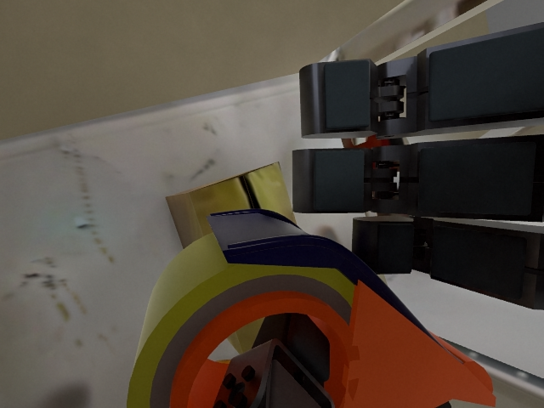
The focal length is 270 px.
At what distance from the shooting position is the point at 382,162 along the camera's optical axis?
10.7 centimetres

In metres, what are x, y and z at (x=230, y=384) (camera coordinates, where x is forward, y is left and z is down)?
(0.081, 0.012, 0.054)

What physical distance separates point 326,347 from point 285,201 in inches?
5.32

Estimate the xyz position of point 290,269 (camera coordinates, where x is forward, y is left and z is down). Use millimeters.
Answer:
(94, -6, 23)

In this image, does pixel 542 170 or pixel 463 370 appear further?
pixel 463 370

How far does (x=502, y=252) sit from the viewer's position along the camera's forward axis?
9.6 cm

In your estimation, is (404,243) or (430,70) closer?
(430,70)

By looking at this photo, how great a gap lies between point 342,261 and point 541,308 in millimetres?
68

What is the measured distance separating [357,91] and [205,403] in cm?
13.3

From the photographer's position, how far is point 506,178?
0.083 m

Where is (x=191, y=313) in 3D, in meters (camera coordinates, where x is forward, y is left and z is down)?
(0.085, 0.025, 0.034)

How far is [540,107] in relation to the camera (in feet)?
0.250

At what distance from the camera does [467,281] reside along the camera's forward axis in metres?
0.106

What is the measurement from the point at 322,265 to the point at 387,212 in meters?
0.036

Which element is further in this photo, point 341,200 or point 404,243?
point 404,243

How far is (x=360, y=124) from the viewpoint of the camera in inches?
3.65

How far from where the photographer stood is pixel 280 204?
0.731 feet

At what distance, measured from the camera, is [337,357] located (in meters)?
0.108

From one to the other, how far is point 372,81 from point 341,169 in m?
0.033

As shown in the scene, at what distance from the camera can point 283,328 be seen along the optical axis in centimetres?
9.8

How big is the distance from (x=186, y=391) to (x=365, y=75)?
11.6 cm
